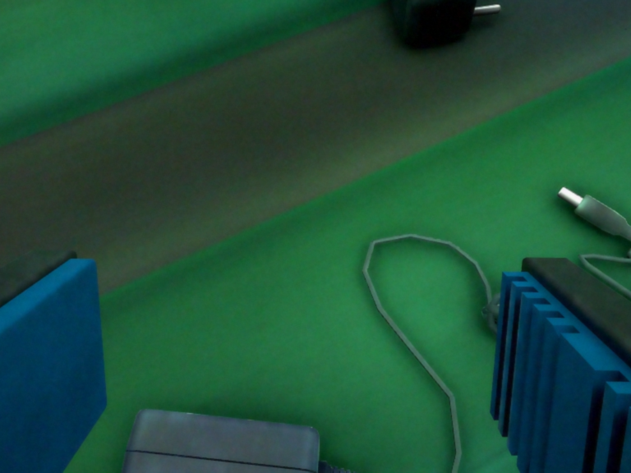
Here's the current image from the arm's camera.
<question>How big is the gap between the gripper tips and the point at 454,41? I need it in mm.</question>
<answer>approx. 289 mm</answer>
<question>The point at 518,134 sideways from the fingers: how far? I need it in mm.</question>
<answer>right by 99 mm</answer>
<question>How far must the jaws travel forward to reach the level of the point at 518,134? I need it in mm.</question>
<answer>approx. 231 mm</answer>
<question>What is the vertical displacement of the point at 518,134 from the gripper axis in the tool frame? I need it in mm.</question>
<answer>up by 8 mm</answer>
